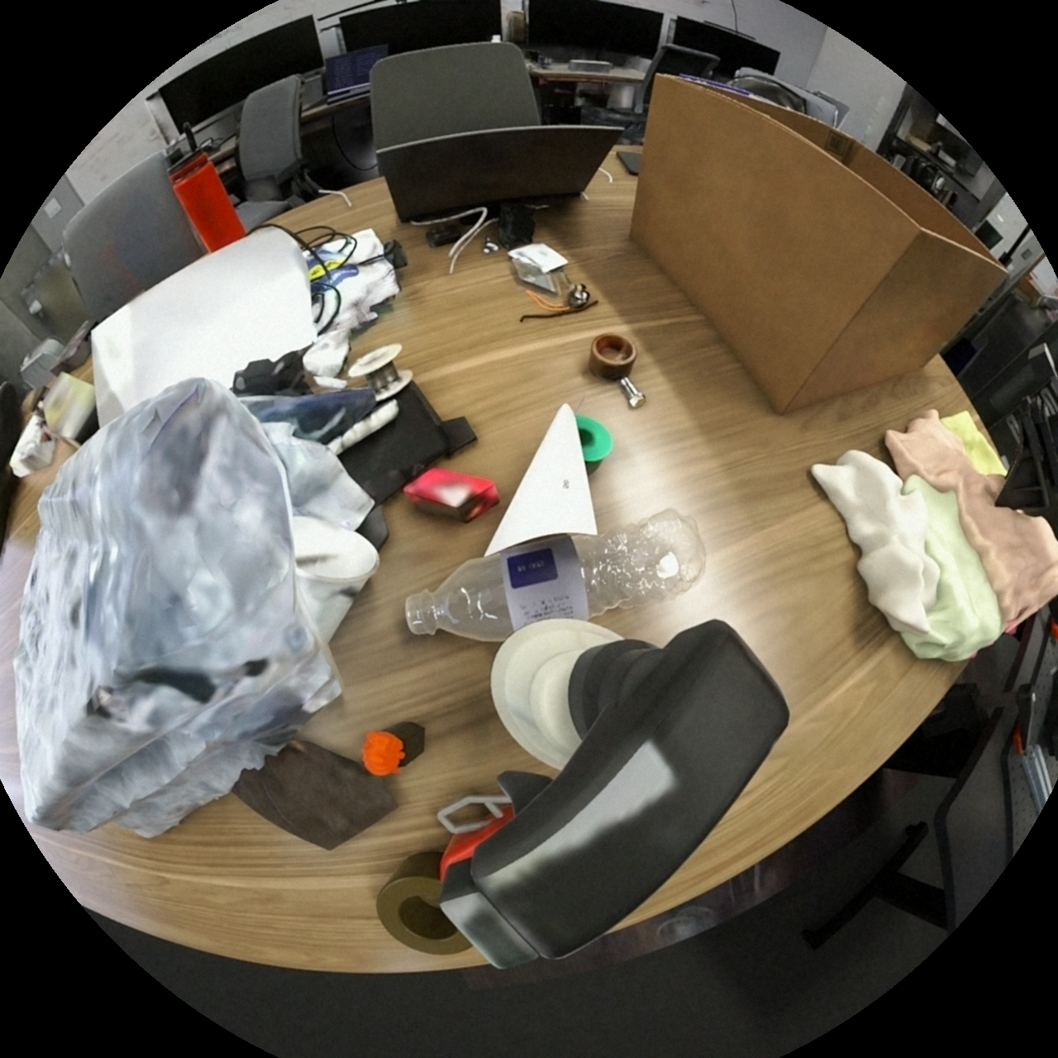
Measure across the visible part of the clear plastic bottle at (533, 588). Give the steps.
Physical size ≈ 21.1 cm
Edge pixels: (407, 620), (704, 545)
Size in pixels = √((704 − 407)² + (620 − 545)²) = 306 px
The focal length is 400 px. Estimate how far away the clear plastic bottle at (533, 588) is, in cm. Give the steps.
Depth = focal length × physical size ÷ size in pixels = 400 × 21.1 ÷ 306 = 27.6 cm
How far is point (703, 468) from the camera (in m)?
0.35
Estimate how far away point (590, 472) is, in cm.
33.1
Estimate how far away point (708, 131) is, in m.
0.24
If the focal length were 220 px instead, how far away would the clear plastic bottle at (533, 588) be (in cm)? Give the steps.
Depth = focal length × physical size ÷ size in pixels = 220 × 21.1 ÷ 306 = 15.2 cm
